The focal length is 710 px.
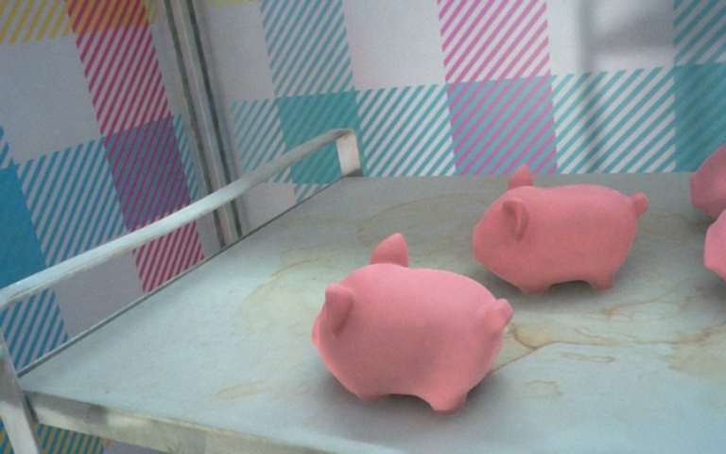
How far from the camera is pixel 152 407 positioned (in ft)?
0.565

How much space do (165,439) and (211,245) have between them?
585 mm

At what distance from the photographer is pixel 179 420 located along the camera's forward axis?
165 mm

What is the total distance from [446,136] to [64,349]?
0.439 m

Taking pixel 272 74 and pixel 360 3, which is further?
pixel 272 74

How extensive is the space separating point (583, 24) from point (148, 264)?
435 mm

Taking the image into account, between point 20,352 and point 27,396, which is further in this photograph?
point 20,352

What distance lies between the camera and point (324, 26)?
624 millimetres

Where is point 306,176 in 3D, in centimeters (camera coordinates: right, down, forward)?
(-5.5, -4.9, 68.9)

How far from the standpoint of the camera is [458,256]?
0.764ft

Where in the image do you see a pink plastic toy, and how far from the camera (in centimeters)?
[561,239], 18.9 centimeters

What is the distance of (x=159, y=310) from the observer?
8.99 inches

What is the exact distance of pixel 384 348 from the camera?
14.8cm

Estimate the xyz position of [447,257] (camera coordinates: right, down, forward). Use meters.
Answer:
(0.028, 0.010, 0.234)

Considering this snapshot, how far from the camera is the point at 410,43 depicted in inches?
23.29

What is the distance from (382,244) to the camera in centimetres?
17.0

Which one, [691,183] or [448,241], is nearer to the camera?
[691,183]

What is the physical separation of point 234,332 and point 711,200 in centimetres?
14.8
